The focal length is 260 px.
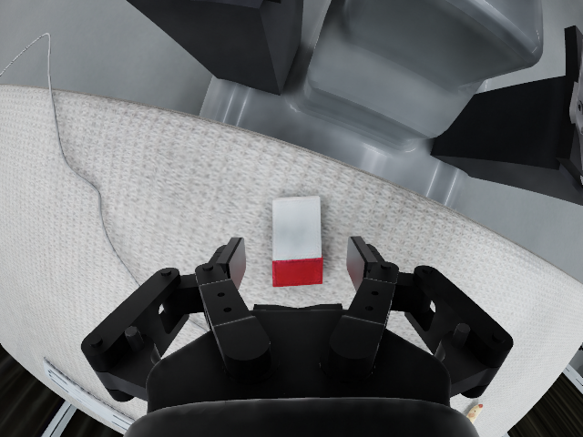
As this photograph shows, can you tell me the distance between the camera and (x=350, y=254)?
0.145 metres

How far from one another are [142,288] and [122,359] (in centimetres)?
3.4

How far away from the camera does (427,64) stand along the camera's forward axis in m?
0.264

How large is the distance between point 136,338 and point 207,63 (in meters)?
0.432

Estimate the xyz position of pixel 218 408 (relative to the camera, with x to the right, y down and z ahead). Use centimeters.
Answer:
(-0.9, 2.3, 2.5)

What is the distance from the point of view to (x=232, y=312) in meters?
0.072

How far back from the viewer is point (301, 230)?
0.185 m

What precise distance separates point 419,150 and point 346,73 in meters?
0.290

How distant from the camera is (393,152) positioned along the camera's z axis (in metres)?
0.523

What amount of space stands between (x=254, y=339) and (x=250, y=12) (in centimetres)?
22.9

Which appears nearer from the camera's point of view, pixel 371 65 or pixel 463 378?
pixel 463 378

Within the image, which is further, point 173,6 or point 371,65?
point 371,65

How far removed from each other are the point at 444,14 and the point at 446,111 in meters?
0.206

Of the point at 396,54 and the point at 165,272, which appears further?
the point at 396,54

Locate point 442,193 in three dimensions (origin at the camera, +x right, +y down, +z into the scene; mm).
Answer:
(354, -59, 533)

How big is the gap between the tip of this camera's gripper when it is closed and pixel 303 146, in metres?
0.411

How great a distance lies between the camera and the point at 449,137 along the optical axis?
453 millimetres

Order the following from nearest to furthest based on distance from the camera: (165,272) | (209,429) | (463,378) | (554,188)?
(209,429), (463,378), (165,272), (554,188)

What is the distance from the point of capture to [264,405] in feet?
0.081

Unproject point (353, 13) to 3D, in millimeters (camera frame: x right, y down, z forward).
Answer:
(72, -237, 225)

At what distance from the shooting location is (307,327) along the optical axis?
2.92 inches

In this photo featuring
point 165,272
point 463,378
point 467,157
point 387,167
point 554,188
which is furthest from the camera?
point 387,167

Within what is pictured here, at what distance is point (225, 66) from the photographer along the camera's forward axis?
36.6cm

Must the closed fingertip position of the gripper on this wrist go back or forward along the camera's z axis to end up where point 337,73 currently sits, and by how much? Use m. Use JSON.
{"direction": "forward", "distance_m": 0.183}

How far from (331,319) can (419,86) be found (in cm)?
37.3

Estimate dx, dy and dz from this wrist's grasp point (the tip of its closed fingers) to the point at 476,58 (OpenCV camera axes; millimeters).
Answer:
(201, -196, 41)

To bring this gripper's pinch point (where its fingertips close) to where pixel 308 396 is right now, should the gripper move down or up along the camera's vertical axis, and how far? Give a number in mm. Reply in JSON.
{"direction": "down", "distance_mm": 21}
